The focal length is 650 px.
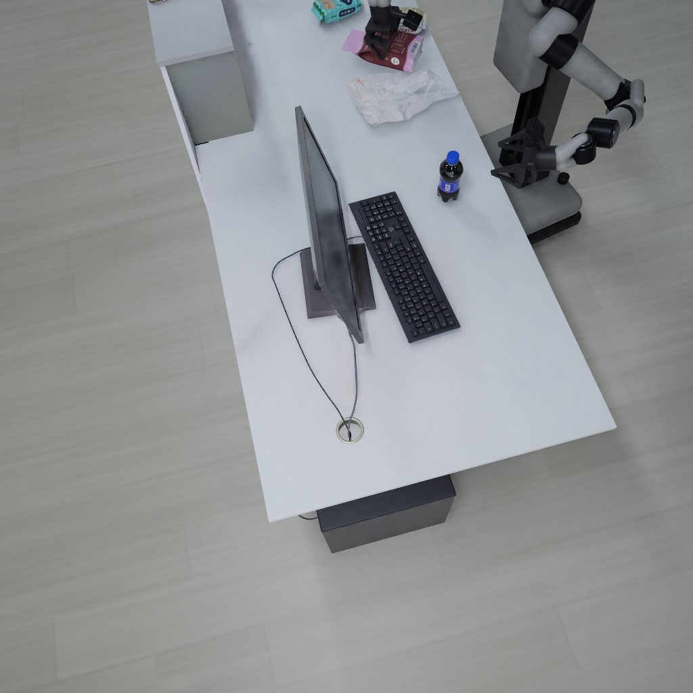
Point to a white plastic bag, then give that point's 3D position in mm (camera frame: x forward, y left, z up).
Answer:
(391, 95), at (1874, -129, 721)

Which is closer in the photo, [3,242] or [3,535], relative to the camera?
[3,535]

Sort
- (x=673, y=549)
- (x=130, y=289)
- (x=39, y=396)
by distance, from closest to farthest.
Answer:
1. (x=673, y=549)
2. (x=39, y=396)
3. (x=130, y=289)

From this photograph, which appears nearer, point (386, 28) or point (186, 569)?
point (386, 28)

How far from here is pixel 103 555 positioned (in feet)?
6.958

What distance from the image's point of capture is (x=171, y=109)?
2.989 metres

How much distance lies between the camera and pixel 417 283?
1.620 metres

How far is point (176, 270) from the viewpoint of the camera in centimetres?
259.8

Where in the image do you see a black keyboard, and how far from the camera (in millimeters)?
[392,243], 1676 millimeters

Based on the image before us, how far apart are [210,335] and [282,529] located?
0.782 metres

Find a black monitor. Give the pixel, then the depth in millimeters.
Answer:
[348, 292], 1445 millimeters

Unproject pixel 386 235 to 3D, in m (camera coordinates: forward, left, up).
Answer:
(1.688, -0.104, 0.288)

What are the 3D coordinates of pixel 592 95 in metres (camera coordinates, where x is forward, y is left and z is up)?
(2.893, -1.091, 1.115)

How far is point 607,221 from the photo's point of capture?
8.504 ft

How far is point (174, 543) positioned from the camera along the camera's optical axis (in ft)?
6.975

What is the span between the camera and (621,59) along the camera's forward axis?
9.772 ft

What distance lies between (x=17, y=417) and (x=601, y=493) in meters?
2.043

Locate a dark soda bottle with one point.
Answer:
[447,176]

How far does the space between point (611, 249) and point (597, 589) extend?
49.96 inches

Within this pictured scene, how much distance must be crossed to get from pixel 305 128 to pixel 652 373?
5.114ft

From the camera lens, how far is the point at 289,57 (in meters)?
2.031
